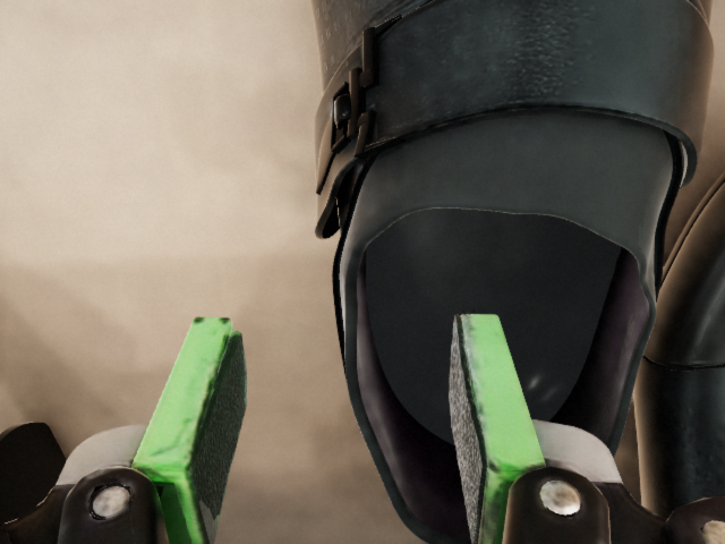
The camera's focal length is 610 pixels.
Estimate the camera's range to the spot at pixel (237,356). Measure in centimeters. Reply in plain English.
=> The spot at pixel (237,356) sits 11.0 centimeters from the camera.
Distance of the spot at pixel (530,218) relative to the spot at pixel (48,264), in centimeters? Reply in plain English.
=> The 3D distance between the spot at pixel (48,264) and the spot at pixel (530,218) comes to 18.9 centimeters.
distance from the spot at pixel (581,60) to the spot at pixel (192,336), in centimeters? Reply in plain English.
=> As the crow flies, the spot at pixel (581,60) to the spot at pixel (192,336) is 8.0 centimeters.
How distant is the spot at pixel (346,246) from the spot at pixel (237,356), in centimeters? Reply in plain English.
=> The spot at pixel (346,246) lies at a distance from the spot at pixel (237,356) of about 3.3 centimeters.
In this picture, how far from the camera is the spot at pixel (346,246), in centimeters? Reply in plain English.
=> The z-distance from the camera to the spot at pixel (346,246) is 12.9 centimeters.
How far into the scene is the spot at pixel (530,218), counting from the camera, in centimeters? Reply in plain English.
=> The distance from the camera to the spot at pixel (530,218) is 17.1 centimeters.
